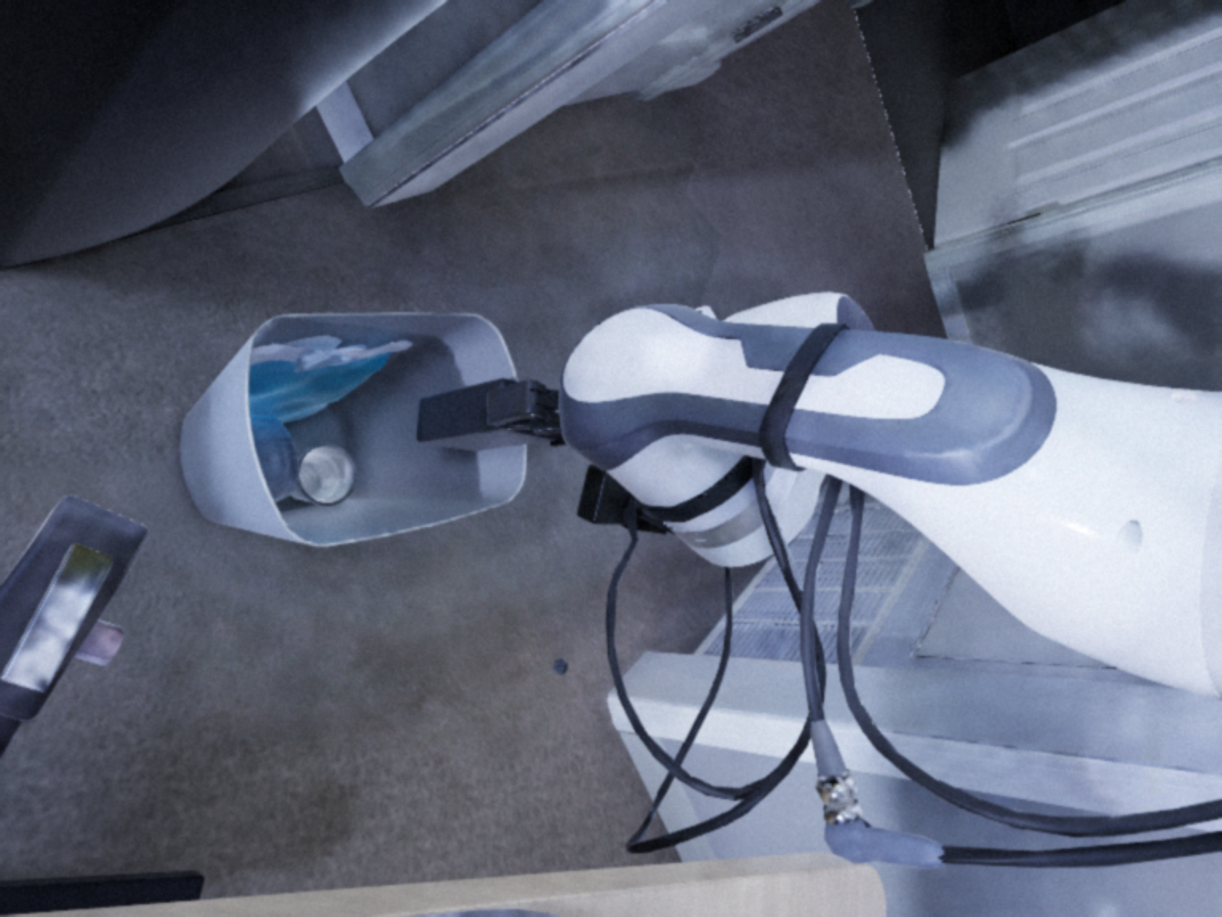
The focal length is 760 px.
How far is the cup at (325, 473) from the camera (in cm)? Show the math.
Actual span ≈ 7.4 cm
Edge pixels: (320, 506), (331, 444)
Span in the image = √((331 − 320)² + (506 − 444)²) = 63 px
Distance = focal length × actual span / span in the image = 760 × 7.4 / 63 = 89.3 cm
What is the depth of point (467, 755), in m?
1.054
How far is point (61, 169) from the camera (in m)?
0.556
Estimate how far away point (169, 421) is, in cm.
84.0
